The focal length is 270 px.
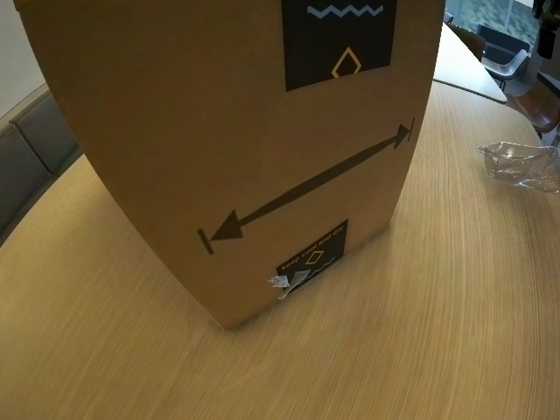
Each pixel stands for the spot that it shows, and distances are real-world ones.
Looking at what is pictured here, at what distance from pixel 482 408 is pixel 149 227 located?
29.0 centimetres

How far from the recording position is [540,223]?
10.21 inches

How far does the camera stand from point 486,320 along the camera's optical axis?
197 mm

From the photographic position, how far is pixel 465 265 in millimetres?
240

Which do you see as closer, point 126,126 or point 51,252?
point 126,126

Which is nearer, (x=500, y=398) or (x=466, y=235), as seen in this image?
(x=500, y=398)

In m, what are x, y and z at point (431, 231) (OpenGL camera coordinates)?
(0.172, -0.024, -0.272)

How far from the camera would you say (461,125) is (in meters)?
0.415

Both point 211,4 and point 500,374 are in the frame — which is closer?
point 211,4

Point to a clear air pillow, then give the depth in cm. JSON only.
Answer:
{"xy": [544, 175], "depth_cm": 23.6}

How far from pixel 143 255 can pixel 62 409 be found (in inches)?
8.07

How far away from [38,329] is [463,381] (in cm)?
45.7

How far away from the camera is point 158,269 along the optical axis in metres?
0.264

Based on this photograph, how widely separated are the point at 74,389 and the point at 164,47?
306 millimetres

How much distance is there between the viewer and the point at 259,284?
192 millimetres

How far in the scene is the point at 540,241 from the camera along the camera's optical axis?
0.241 meters

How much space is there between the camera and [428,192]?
311 mm

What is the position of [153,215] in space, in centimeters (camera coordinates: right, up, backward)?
(-5.0, -0.2, -9.9)
